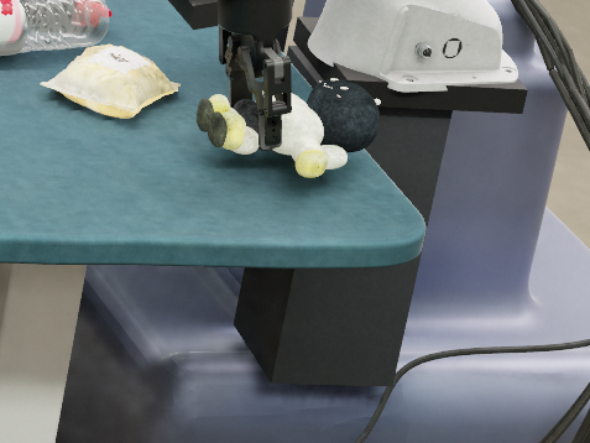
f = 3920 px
Input: Where along the depth axis is the surface at (x=421, y=344), counting from the camera?
A. 1.09 metres
B. 2.19 metres
C. 4.40 metres
Output: C
Input: Depth estimate for the beige food bag located at (x=121, y=86), please.
A. 3.90 metres
B. 6.04 metres
Output: A
Input: Quick sanity check: the surface at (x=250, y=400) more than 7 metres out from the camera?
A. Yes
B. No
Output: B
Input: What is the distance between the camera and the surface at (x=516, y=259)?
A. 21.22 metres
B. 7.52 metres
C. 12.64 metres
D. 4.48 metres
Output: D
Input: what depth is the surface at (x=46, y=338) at
A. 2.04 metres
B. 3.86 metres
Output: B
Input: Please estimate how far the beige food bag located at (x=121, y=86) lies from the surface at (x=516, y=259).
A. 0.42 metres
B. 0.74 metres
C. 2.30 metres
D. 1.31 metres
Output: B
